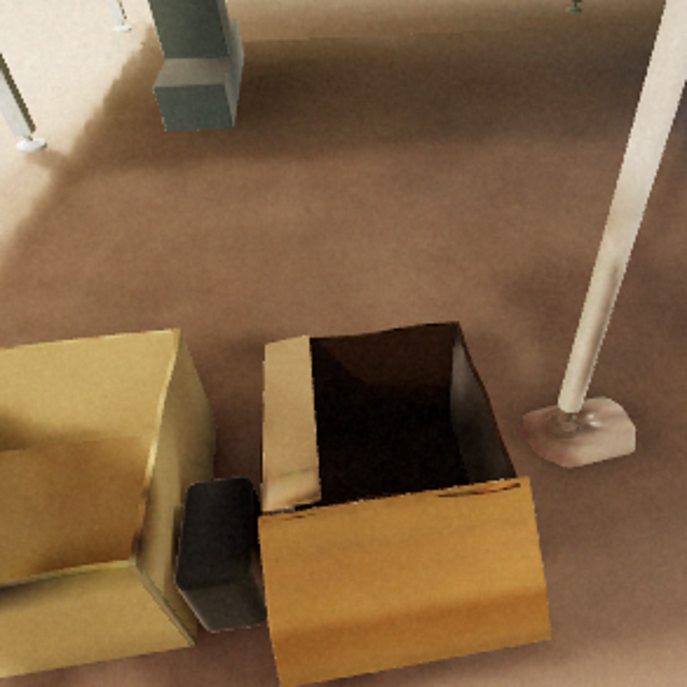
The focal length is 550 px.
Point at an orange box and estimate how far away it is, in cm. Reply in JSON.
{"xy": [406, 451], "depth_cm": 78.3}
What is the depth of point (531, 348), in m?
0.95
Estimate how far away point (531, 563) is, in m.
0.54
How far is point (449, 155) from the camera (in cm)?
151.5
